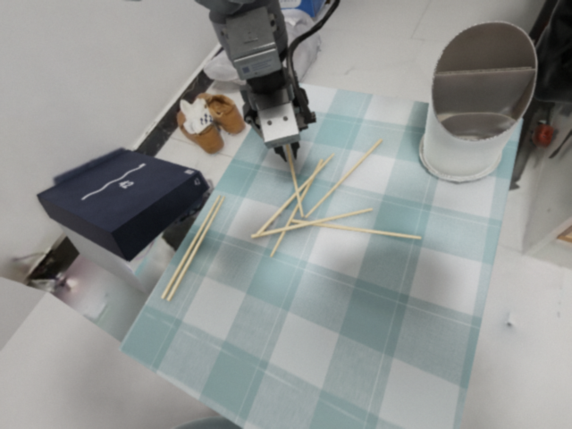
**Question:** Report the depth value at the wooden chopstick near (317,224). (in centimeters) Format: JSON
**Answer:** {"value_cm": 50.7}

**Question:** Let me know the depth of the white utensil holder near (500,92). (in centimeters) Format: JSON
**Answer:** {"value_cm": 41.5}

**Question:** Could you estimate how far the dark navy shoe box near (113,220) is from the camera (centimeters)? Format: JSON
**Answer:** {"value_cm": 84.0}

**Question:** Range to the spot at (262,107) (centimeters)? Format: JSON
**Answer:** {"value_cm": 39.5}

**Question:** What's the spatial distance between the dark navy shoe box near (113,220) and the white utensil holder near (500,92) (centimeters)? Format: JSON
**Answer:** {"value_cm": 87.2}

**Question:** farther from camera: the spot at (456,107) or the spot at (276,134)? Format: JSON
**Answer:** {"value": "spot at (456,107)"}

**Question:** Is it the case that the spot at (64,203) lies farther from the camera than the spot at (510,43)? Format: JSON
**Answer:** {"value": true}

